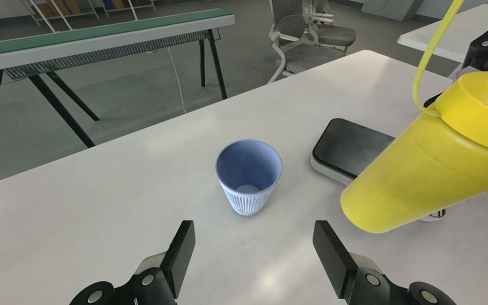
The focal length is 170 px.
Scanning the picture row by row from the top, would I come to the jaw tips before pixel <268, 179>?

No.

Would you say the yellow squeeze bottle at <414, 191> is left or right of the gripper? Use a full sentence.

In this image, the yellow squeeze bottle at <414, 191> sits on the gripper's right.

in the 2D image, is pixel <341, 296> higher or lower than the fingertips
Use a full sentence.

In the 2D image, pixel <341, 296> appears lower than the fingertips.

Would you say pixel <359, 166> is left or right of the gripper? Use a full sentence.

In this image, pixel <359, 166> sits on the gripper's right.

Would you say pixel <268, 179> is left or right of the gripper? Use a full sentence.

In this image, pixel <268, 179> sits on the gripper's right.

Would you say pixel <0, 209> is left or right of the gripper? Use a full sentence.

In this image, pixel <0, 209> sits on the gripper's left.

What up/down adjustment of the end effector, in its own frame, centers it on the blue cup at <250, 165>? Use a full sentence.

The gripper's vertical error to the blue cup at <250, 165>, expressed in its own frame, is 0.012 m down.

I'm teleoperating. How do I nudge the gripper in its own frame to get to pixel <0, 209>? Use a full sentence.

Measured from the fingertips in the end effector's frame, pixel <0, 209> lies 0.409 m left, 0.086 m down and 0.126 m forward.

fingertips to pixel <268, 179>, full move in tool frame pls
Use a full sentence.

Measured from the fingertips in the gripper frame, pixel <268, 179> lies 0.030 m right, 0.027 m down and 0.120 m forward.

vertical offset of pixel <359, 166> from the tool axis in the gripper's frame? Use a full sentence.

The TCP, moving up or down in the gripper frame to center on pixel <359, 166>, needs to go 0.020 m down.

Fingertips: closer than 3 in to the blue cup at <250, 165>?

no

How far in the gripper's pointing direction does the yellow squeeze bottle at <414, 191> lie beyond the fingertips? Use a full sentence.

The axial distance from the jaws to the yellow squeeze bottle at <414, 191> is 0.006 m.

